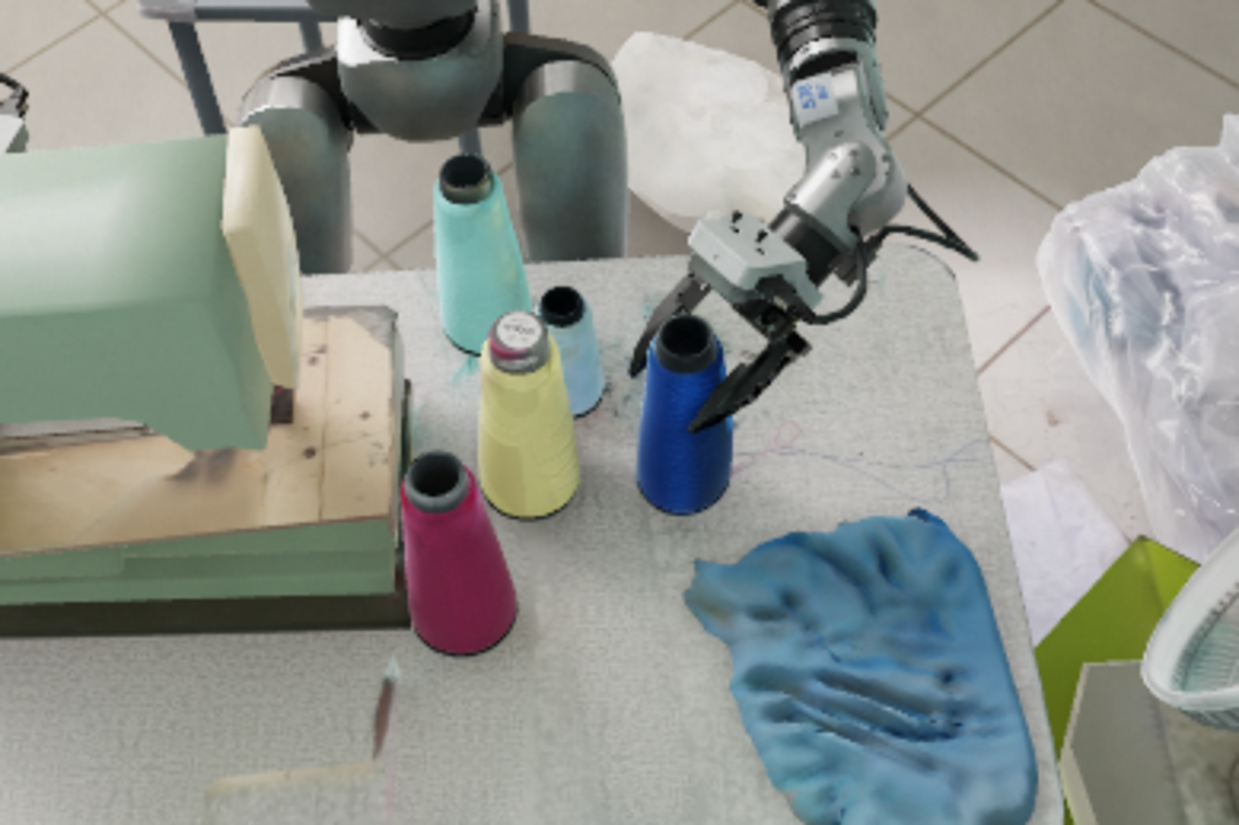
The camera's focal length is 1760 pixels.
Question: What's the distance between the yellow thread cone near (x=517, y=409) and the blue fabric near (x=899, y=743)?
Answer: Straight line: 31.0 centimetres.

Question: What gripper opening do I need for the yellow thread cone near (x=517, y=409)?
Answer: My estimate is 6.1 centimetres.

Question: How wide is the magenta thread cone near (x=460, y=562) where the fingers would close on it?
Answer: Around 6.0 centimetres, I'd say.

